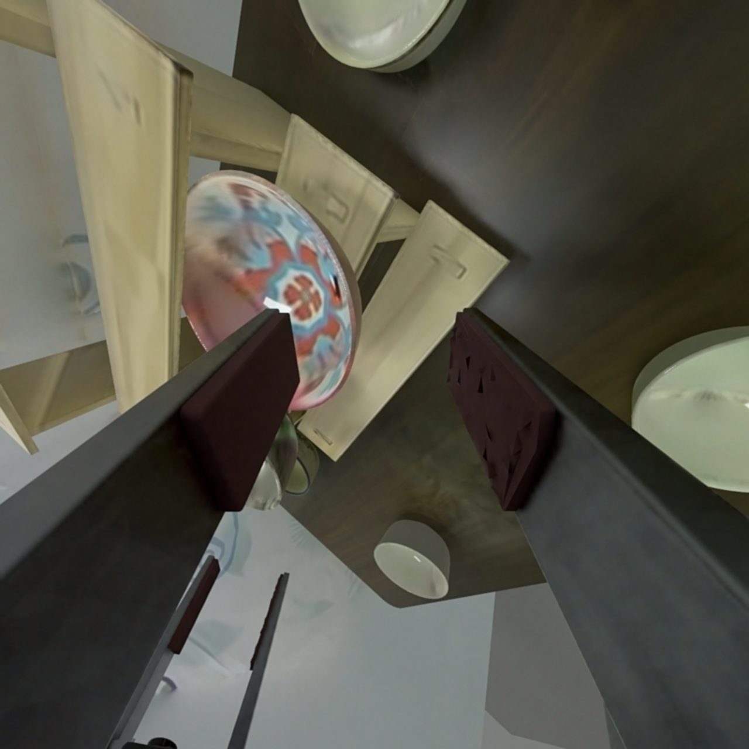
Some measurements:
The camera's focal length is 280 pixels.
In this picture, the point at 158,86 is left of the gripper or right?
Left.
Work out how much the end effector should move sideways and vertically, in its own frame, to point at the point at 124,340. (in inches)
7.1 in to the left, then 1.8 in down.
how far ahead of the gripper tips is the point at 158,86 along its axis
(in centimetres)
~6.7 cm.
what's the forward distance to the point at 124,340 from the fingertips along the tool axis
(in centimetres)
~11.6 cm.
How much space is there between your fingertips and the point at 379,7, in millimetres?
~257 mm.
